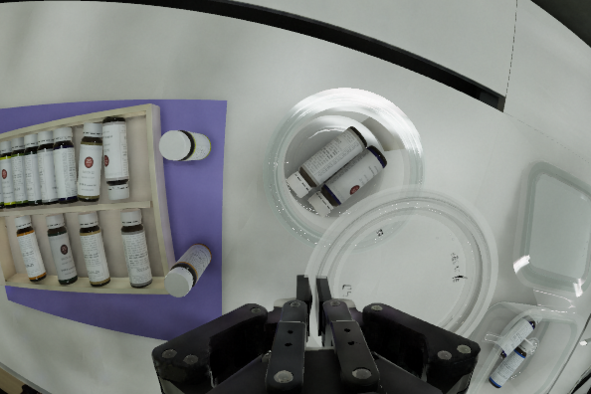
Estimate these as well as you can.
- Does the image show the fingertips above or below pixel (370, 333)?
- Above.
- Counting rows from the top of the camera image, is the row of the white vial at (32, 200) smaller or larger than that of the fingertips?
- Smaller.
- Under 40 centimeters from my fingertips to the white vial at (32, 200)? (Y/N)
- Y.
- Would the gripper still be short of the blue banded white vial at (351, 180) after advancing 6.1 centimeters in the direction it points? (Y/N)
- Y.
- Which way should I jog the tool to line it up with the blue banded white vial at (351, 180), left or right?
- Right.
